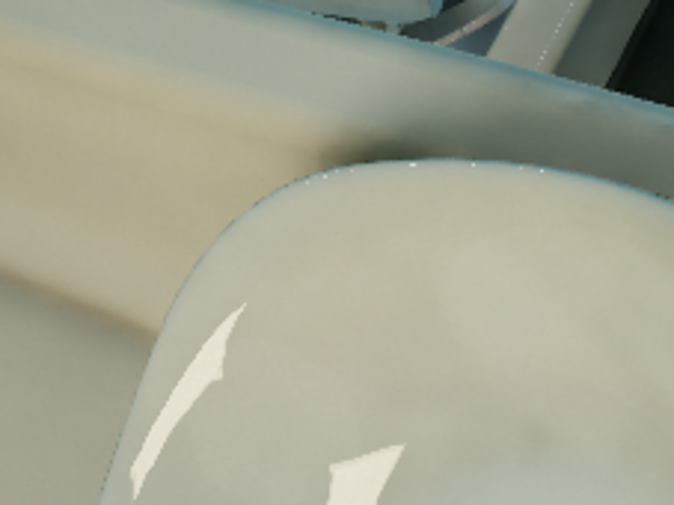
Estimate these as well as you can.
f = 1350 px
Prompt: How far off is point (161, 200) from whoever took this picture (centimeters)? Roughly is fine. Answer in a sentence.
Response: From the viewpoint of this photo, point (161, 200) is 26 centimeters away.

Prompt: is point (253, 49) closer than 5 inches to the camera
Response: Nope.

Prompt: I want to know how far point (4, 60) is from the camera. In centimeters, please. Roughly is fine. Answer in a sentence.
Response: Looking through the camera, point (4, 60) is about 24 centimeters away.

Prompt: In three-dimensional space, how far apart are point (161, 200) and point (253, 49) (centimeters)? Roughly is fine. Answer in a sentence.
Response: In the real scene, point (161, 200) and point (253, 49) are separated by 6 centimeters, point to point.

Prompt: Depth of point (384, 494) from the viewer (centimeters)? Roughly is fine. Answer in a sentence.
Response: In this image, the depth of point (384, 494) is roughly 19 centimeters.

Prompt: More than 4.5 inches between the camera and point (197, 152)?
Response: Yep.

